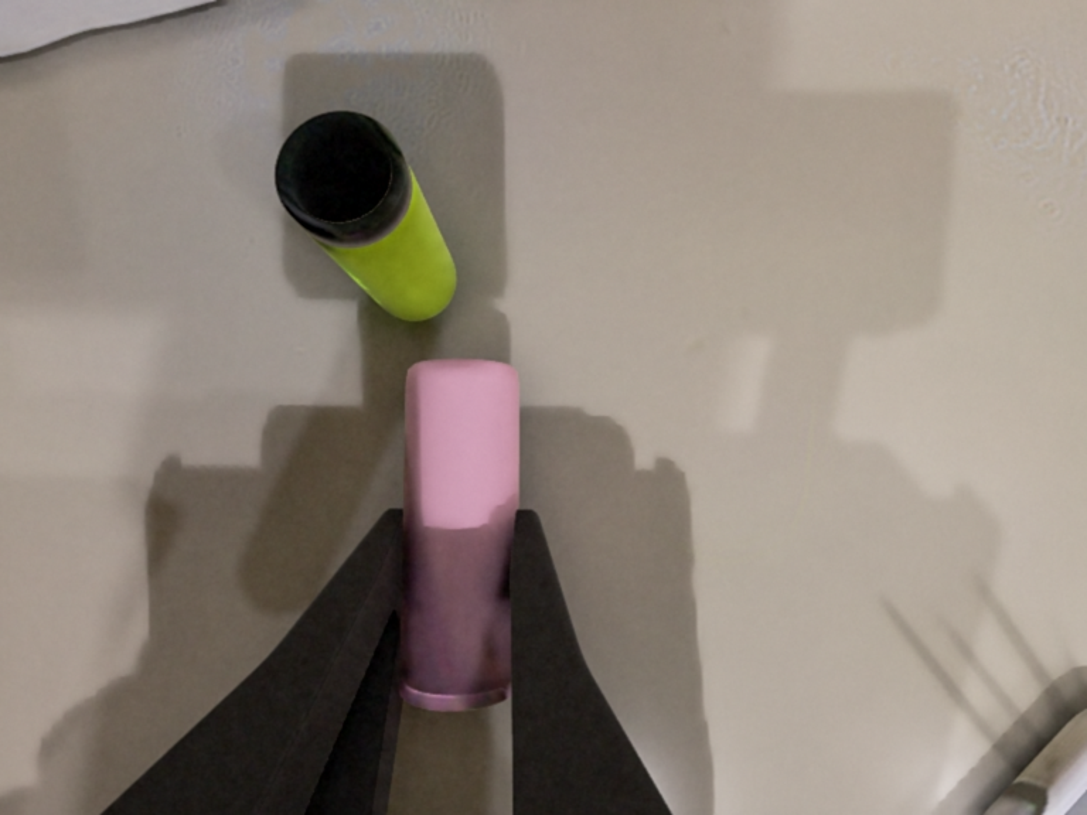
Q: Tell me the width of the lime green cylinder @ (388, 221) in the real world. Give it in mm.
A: About 17 millimetres, judging by the image.
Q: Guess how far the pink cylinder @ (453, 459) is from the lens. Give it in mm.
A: I'd estimate 91 millimetres.
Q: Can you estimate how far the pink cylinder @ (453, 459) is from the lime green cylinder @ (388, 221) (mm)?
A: Best guess: 34 millimetres.
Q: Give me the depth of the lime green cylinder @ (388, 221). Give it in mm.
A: Close to 84 millimetres.
